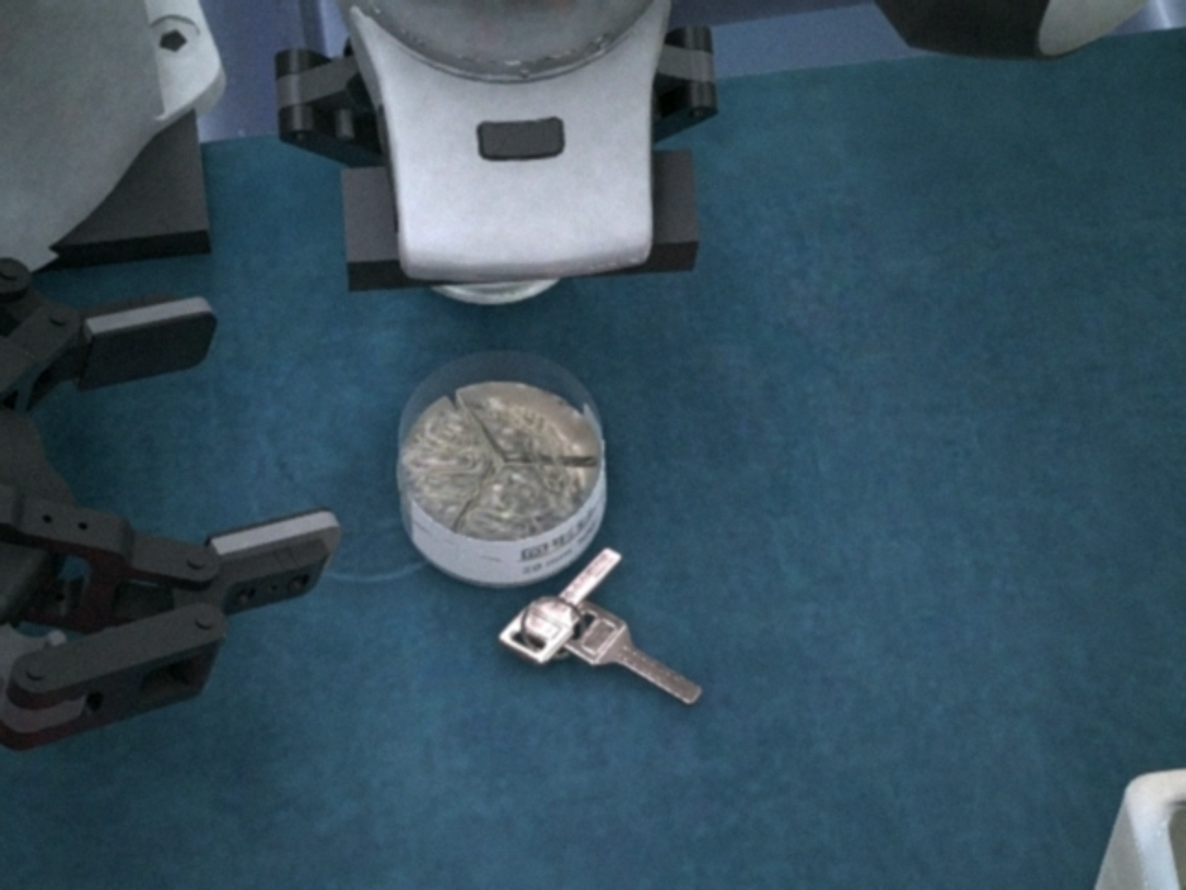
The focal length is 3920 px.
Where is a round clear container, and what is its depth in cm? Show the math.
Location: (493, 540)
Edge pixels: (497, 350), (506, 587)
Size in the image = √((506 - 497)² + (587 - 350)²) = 237 px
Actual size ≈ 6.8 cm
Distance = focal length × actual size / size in the image = 3920 × 6.8 / 237 = 112.5 cm
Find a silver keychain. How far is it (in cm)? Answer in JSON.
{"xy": [599, 638], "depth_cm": 110.5}
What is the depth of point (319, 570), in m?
1.013
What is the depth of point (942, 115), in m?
1.207
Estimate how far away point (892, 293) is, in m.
1.172
